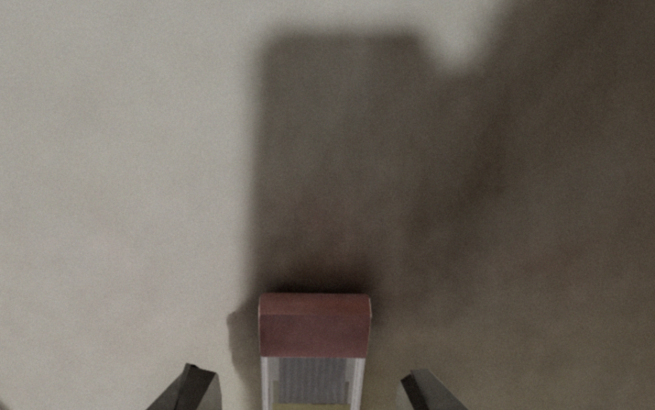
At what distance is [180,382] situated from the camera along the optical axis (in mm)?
103

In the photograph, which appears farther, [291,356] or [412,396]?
[291,356]

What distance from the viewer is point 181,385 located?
4.01 inches

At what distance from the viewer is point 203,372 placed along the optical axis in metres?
0.110

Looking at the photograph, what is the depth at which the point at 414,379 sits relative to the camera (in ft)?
0.351

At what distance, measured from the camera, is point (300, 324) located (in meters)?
0.119

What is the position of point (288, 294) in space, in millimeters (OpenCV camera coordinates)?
(-7, 15, 121)

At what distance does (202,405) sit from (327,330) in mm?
29

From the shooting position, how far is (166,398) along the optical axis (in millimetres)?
97

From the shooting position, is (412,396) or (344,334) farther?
(344,334)

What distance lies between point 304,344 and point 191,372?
22 mm

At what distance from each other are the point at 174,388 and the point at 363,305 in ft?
0.112

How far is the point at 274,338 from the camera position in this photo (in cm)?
12.1

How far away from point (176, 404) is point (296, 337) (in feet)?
0.098

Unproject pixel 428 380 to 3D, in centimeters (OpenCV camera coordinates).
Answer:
(1.4, 2.5, 10.6)

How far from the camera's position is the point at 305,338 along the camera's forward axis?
121mm
